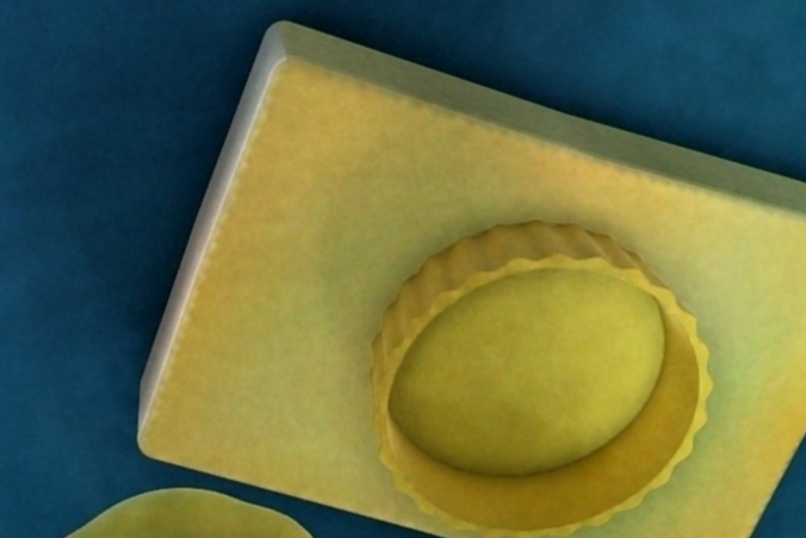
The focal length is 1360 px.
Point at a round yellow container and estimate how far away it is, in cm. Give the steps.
Location: (512, 350)
Edges: (371, 398), (708, 359)
Span in pixels = √((708 − 371)² + (398 − 359)²) = 339 px
Real span ≈ 4.6 cm
Depth = focal length × real span ÷ span in pixels = 1360 × 4.6 ÷ 339 = 18.5 cm
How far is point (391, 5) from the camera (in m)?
0.205
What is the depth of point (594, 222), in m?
0.192
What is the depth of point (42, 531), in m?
0.245
